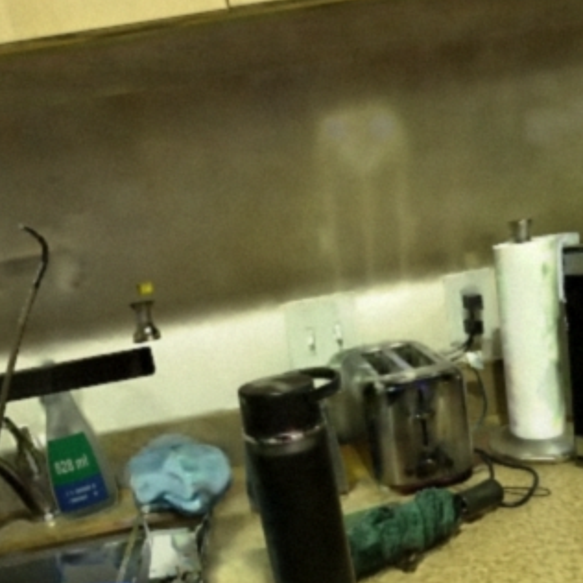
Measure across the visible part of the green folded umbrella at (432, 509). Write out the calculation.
Real size ~ 6.7 cm
Edge pixels: (423, 488), (447, 543)
Size in pixels = sqrt((447 - 423)**2 + (543 - 488)**2) = 60 px
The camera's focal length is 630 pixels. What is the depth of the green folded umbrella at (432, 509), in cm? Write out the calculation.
Depth = focal length * real size / size in pixels = 630 * 6.7 / 60 = 70.3 cm
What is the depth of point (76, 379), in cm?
46.4
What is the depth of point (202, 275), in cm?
100.2
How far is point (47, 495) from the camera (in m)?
0.978
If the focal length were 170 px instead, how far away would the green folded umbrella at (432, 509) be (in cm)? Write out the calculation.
Depth = focal length * real size / size in pixels = 170 * 6.7 / 60 = 19.0 cm
